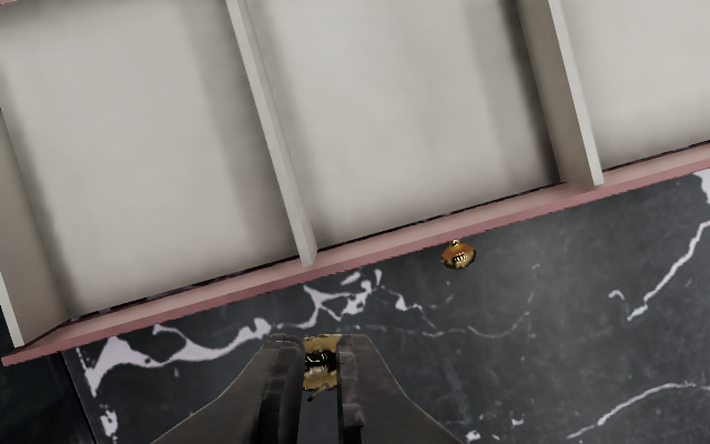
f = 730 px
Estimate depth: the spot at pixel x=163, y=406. About 21.2 centimetres.
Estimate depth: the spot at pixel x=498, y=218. About 17.0 centimetres.
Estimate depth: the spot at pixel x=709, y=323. About 21.1 centimetres.
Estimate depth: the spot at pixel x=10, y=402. About 21.5 centimetres.
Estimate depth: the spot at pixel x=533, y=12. About 18.3 centimetres.
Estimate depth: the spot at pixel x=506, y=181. About 20.0 centimetres.
